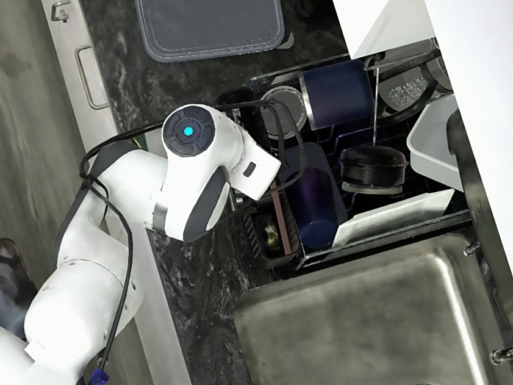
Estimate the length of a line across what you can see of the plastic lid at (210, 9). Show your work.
True size ≈ 22.7 cm
Edge pixels: (137, 19), (280, 1)
Size in the image = √((280 − 137)² + (19 − 1)²) = 144 px
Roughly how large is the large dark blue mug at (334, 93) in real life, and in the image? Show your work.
True size ≈ 10.1 cm
Edge pixels: (304, 101), (370, 85)
Size in the image = √((370 − 304)² + (101 − 85)²) = 68 px
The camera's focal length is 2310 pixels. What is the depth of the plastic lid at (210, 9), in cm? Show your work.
Depth = focal length × true size / size in the image = 2310 × 22.7 / 144 = 364.1 cm
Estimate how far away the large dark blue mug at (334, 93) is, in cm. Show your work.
Depth = focal length × true size / size in the image = 2310 × 10.1 / 68 = 343.1 cm
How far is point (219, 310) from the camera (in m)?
3.554
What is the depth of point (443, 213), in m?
3.617
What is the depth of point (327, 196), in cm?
345.3
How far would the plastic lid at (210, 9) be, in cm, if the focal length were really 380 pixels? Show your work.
Depth = focal length × true size / size in the image = 380 × 22.7 / 144 = 59.9 cm
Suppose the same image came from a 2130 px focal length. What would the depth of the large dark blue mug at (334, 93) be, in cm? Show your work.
Depth = focal length × true size / size in the image = 2130 × 10.1 / 68 = 316.4 cm
